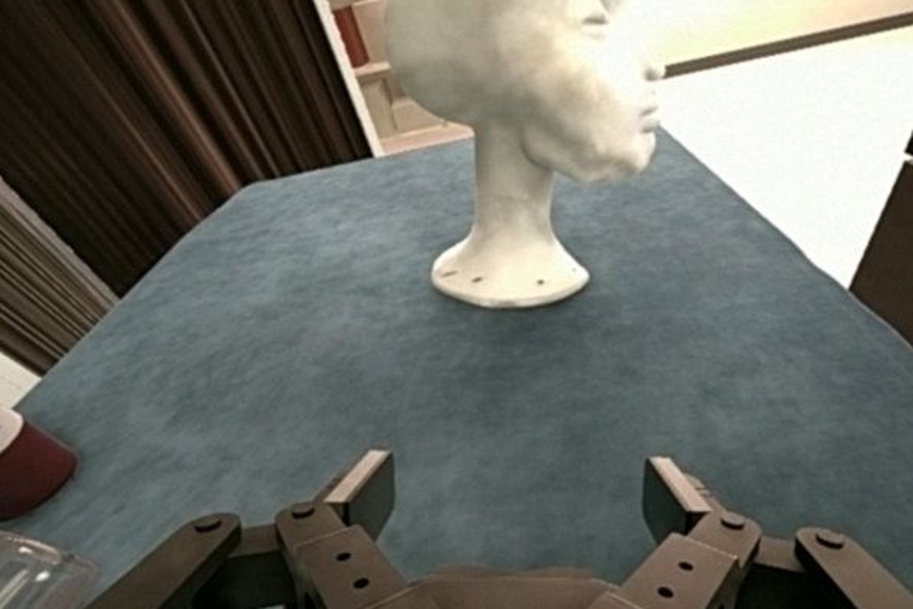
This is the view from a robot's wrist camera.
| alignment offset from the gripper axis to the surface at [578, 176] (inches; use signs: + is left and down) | [-1.5, -5.5] |
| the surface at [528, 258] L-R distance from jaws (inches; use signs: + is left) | -0.2 |
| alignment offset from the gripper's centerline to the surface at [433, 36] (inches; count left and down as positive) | [2.1, -8.4] |
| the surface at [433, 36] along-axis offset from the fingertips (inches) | 5.7 |
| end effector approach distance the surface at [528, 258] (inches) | 8.6 |
